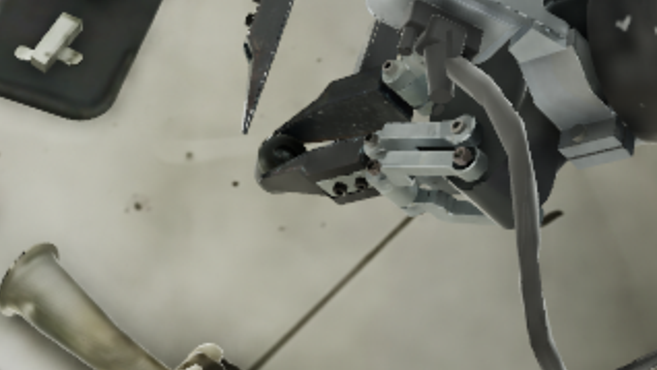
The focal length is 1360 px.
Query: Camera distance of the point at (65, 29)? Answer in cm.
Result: 64.9 centimeters, roughly.
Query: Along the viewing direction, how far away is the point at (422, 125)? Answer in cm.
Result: 44.1 centimeters.
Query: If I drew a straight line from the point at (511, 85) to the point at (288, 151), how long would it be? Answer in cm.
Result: That's roughly 11.7 centimeters.
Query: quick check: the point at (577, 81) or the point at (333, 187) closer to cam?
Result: The point at (577, 81) is nearer.
